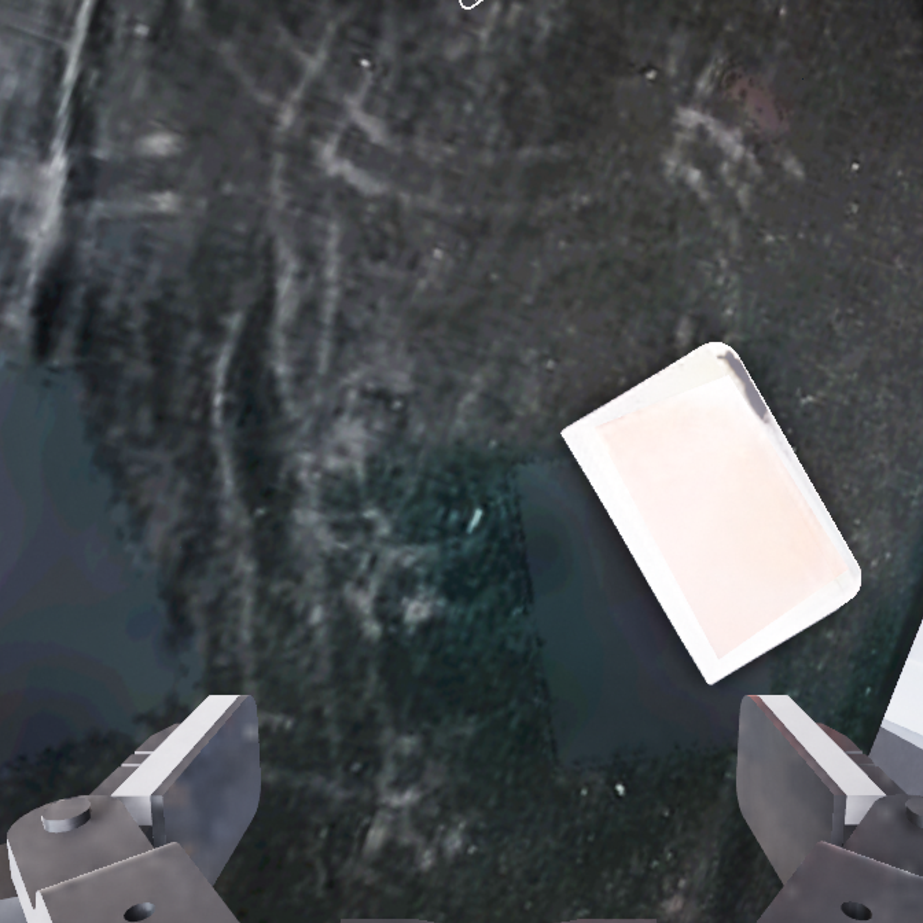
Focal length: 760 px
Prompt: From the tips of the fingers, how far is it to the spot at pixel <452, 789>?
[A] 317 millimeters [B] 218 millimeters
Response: [B]

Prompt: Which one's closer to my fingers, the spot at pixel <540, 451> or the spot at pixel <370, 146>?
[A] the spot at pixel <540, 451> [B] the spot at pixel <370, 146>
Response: [A]

